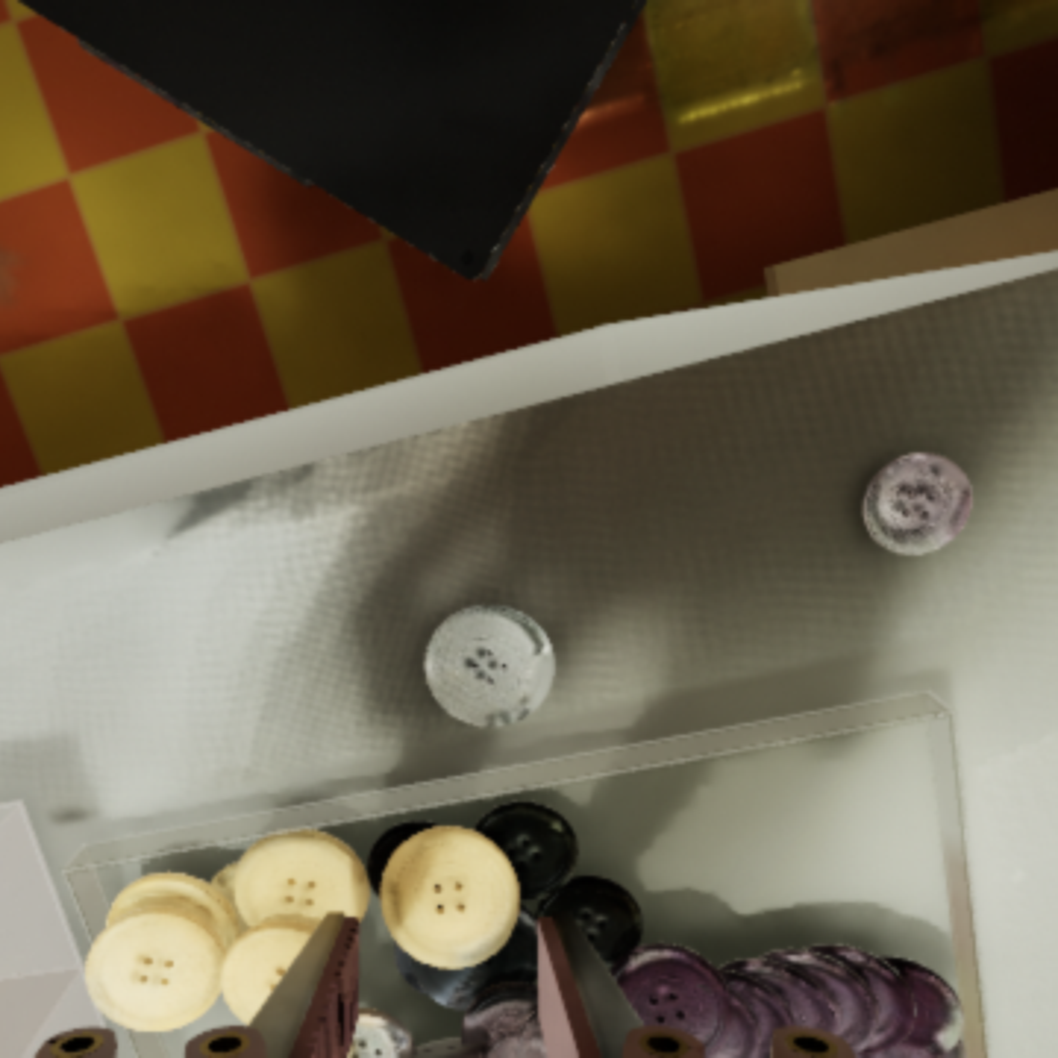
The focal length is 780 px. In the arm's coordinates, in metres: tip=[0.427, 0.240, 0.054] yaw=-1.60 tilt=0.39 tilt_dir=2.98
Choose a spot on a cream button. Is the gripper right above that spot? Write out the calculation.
Cream button: at (480, 924)
Spot straight below the gripper: (450, 939)
Gap right in the image ≈ 0.006 m
Gap up in the image ≈ 0.004 m
Image right, in the arm's axes = (cos(yaw), sin(yaw)) = (cos(-1.60), sin(-1.60)) = (-0.029, -1.000)
Image up, in the arm's axes = (-sin(yaw), cos(yaw)) = (1.000, -0.029)
Move = gap right · image right + gap up · image up = 0.006 · (-0.029, -1.000) + 0.004 · (1.000, -0.029) = (0.004, -0.006) m
Target = tip + move = (0.427, 0.240) + (0.004, -0.006) = (0.431, 0.234) m
Length of the move = √(0.004² + (-0.006)²) = 0.007 m
Lined up (within 0.02 m)? 0.007 < 0.02, so yes
